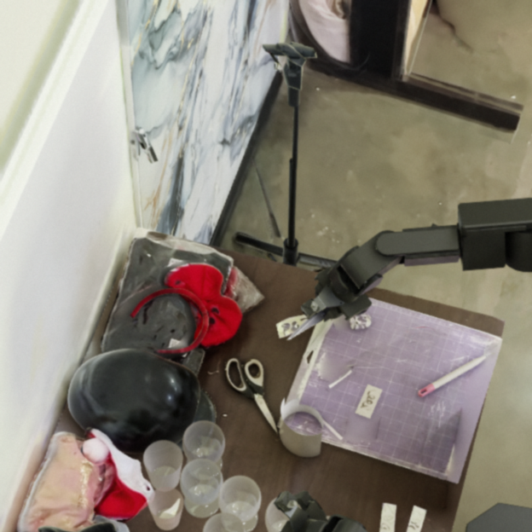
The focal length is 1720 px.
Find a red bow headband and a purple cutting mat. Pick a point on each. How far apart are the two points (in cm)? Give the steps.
Red bow headband: pixel (211, 307), depth: about 327.8 cm
Purple cutting mat: pixel (440, 443), depth: about 321.5 cm
Offset in the image plane: about 50.0 cm
Depth offset = 327.8 - 321.5 = 6.3 cm
Straight-line distance = sqrt(offset in the image plane^2 + depth offset^2) = sqrt(50.0^2 + 6.3^2) = 50.4 cm
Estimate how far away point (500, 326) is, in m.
3.349
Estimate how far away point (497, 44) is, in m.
4.682
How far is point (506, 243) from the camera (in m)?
3.113
